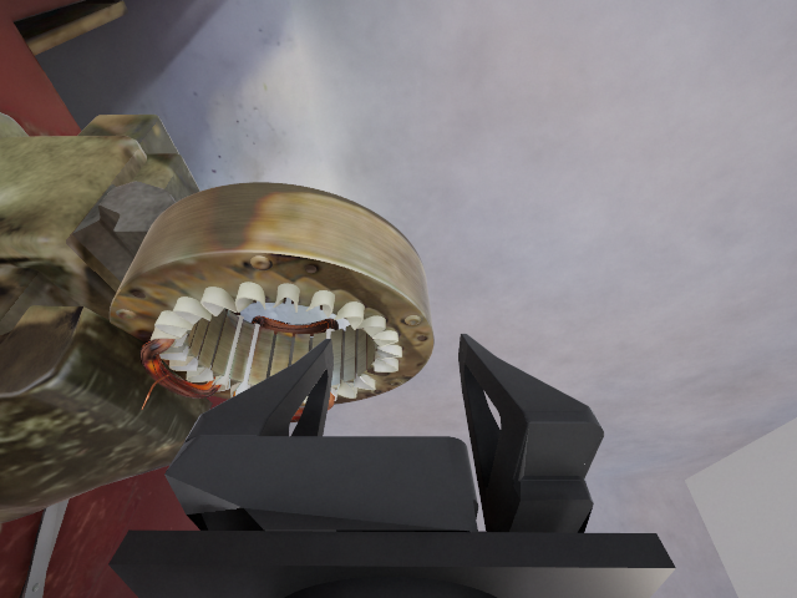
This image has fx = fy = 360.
- the point at [303, 189] along-axis distance ahead of gripper: 1.1 cm
- the point at [10, 268] forward distance from tips along the approach axis: 3.7 cm
- fingertip-to-point at [303, 189] lateral offset: left by 3.6 cm
- forward distance from fingertips along the approach axis to the point at [51, 249]: 3.4 cm
- the point at [10, 268] left-right offset from the gripper axis: left by 20.1 cm
- the point at [51, 249] left/right of gripper: left
- up/down move to align with the point at [303, 189] (tool frame): up by 7.0 cm
